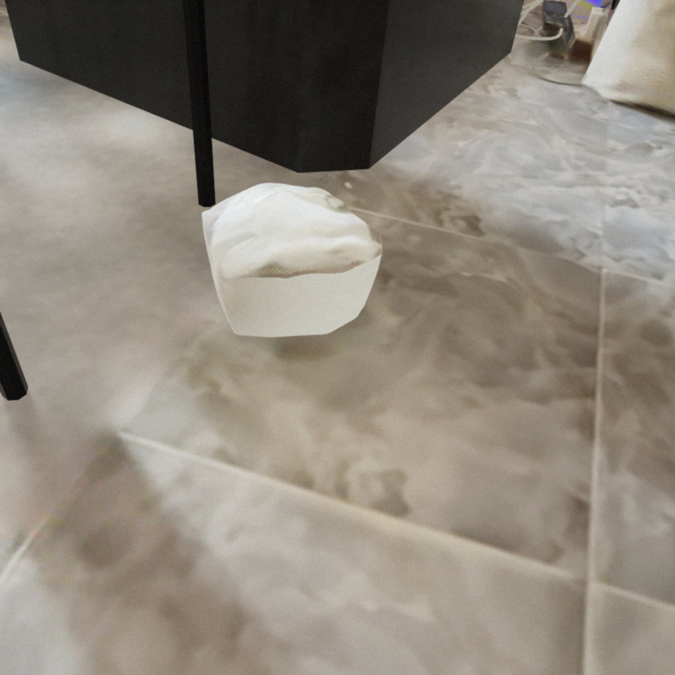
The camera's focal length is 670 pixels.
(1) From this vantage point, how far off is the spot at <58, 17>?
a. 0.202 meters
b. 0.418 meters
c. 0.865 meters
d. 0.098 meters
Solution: c
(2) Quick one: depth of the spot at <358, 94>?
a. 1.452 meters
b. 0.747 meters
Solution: b
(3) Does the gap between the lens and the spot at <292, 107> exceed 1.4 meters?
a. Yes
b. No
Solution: b
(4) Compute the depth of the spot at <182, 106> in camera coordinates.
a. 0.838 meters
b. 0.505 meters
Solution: a
